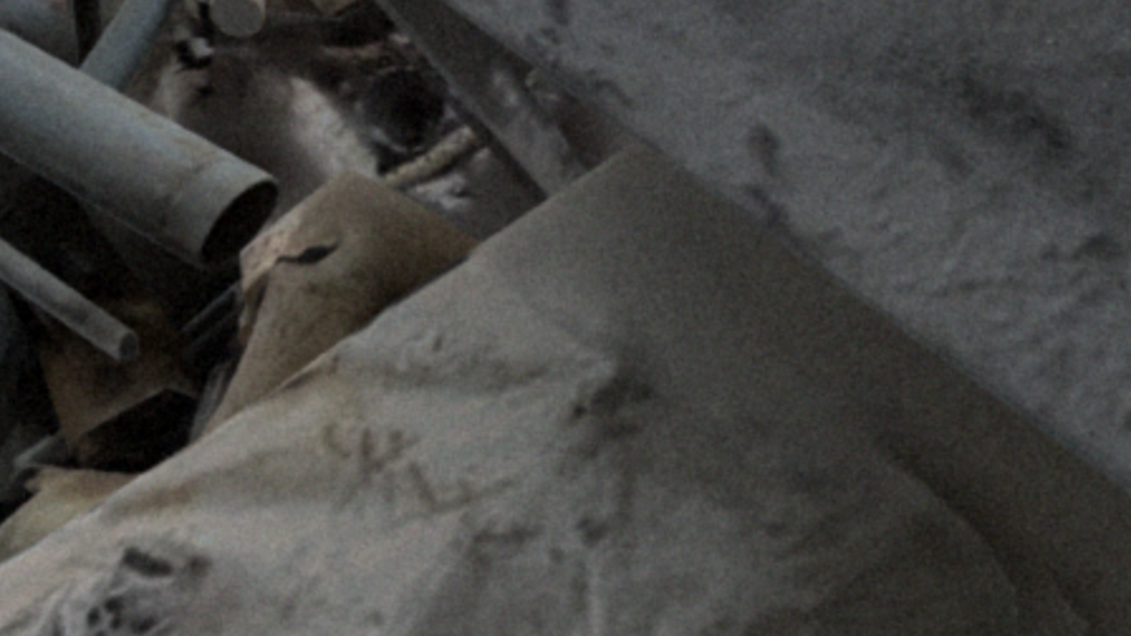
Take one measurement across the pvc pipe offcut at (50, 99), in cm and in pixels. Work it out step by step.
Real size ~ 9.7 cm
Endpoints: (16, 161), (69, 65)
Size in pixels = sqrt((69 - 16)**2 + (161 - 65)**2) = 110 px
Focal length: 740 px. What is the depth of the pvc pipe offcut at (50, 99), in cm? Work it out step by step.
Distance = focal length * real size / size in pixels = 740 * 9.7 / 110 = 65.3 cm
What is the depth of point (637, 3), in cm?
17.4
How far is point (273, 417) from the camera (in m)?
0.32
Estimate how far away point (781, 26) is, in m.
0.17
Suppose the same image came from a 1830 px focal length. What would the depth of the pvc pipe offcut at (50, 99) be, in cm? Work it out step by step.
Distance = focal length * real size / size in pixels = 1830 * 9.7 / 110 = 161.4 cm
